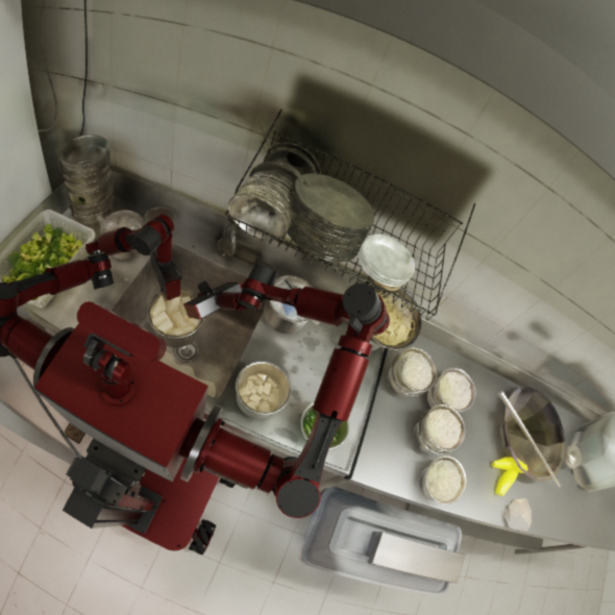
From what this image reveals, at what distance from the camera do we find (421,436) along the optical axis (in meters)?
1.245

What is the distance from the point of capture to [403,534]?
126.7 cm

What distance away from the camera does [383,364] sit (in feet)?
4.753

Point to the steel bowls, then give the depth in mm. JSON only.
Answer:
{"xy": [267, 187], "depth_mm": 923}

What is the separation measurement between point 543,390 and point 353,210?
1377mm

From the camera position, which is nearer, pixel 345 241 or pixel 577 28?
pixel 577 28

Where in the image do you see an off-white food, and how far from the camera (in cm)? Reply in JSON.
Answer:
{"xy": [439, 431], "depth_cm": 121.5}

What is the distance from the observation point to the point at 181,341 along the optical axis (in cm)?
109.3

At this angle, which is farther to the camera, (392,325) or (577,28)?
(392,325)

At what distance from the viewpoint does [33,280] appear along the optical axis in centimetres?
75.7

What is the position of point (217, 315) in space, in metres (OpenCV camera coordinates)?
(-0.430, 0.037, 1.750)

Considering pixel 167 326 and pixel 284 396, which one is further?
pixel 284 396

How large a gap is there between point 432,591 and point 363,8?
1.848m

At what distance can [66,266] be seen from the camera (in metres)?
0.862

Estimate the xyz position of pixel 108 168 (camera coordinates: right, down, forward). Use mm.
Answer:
(-724, -516, 1175)

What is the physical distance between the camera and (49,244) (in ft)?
3.961

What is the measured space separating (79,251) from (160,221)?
0.592 meters

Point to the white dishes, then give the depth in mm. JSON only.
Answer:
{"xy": [394, 269], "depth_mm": 1072}

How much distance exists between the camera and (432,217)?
115.4 centimetres

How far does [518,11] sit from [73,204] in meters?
1.466
